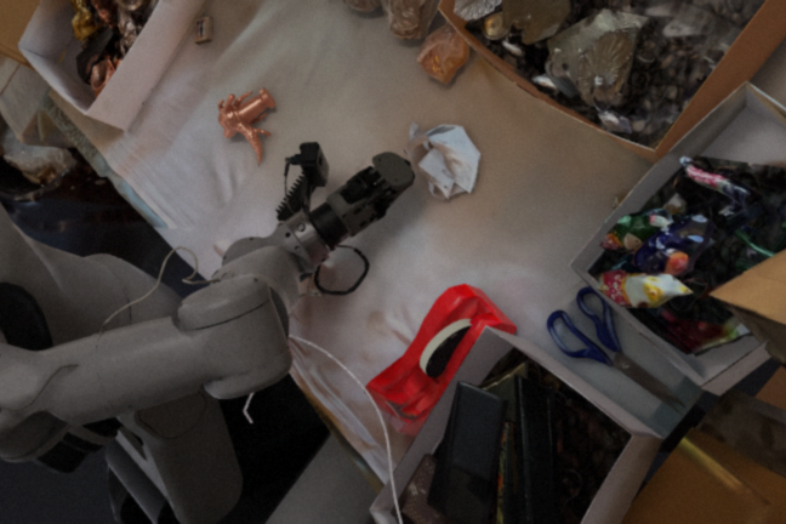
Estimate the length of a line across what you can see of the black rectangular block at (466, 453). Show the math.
True size ≈ 7.5 cm
Opposite edges: (440, 447), (498, 462)
Size in the image = √((498 - 440)² + (462 - 447)²) = 60 px
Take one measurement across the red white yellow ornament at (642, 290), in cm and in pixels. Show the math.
True size ≈ 10.3 cm
Opposite edges: (597, 286), (683, 294)
Size in the image = √((683 - 597)² + (294 - 286)²) = 86 px
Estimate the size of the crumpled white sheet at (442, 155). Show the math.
True size ≈ 7.9 cm
Opposite edges: (419, 171), (469, 139)
Size in the image = √((469 - 419)² + (171 - 139)²) = 59 px
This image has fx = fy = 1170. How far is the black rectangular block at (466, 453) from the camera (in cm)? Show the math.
Depth = focal length · true size / size in the image = 1170 · 7.5 / 60 = 146.2 cm
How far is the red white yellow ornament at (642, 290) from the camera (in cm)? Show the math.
Depth = focal length · true size / size in the image = 1170 · 10.3 / 86 = 140.1 cm
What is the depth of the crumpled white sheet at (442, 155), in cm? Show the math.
Depth = focal length · true size / size in the image = 1170 · 7.9 / 59 = 156.7 cm
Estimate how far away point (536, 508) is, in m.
1.339
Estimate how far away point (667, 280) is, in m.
1.301
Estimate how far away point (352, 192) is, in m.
1.536
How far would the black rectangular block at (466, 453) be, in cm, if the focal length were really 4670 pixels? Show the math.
Depth = focal length · true size / size in the image = 4670 · 7.5 / 60 = 583.8 cm
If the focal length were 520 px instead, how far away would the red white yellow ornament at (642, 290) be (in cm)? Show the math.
Depth = focal length · true size / size in the image = 520 · 10.3 / 86 = 62.3 cm
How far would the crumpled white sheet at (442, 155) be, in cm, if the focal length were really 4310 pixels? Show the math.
Depth = focal length · true size / size in the image = 4310 · 7.9 / 59 = 577.1 cm
